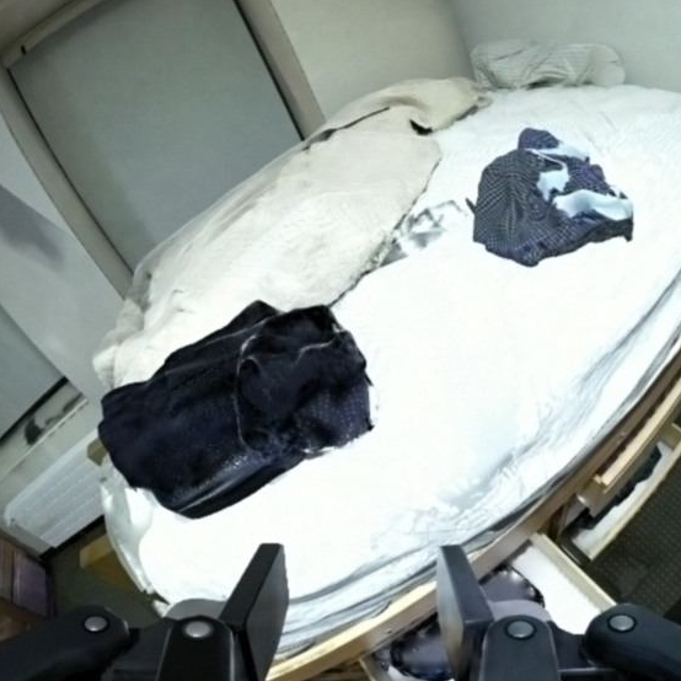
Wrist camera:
Query: Is the gripper lined up with the spot at [438, 348] to within 2 inches? Write 1 for yes and 0 for no.
Result: 0
Query: Which of these is nearer to the robot's fingertips: the spot at [166, 537] or the spot at [380, 567]?
Result: the spot at [380, 567]
Query: Give the straight-line distance between the black cloth at [310, 396] and the tool tip. Report lengths in inches.
Result: 12.1 inches
Query: How far does the hand have to reach forward to get level with the spot at [438, 348] (inches)?
Result: 13.7 inches
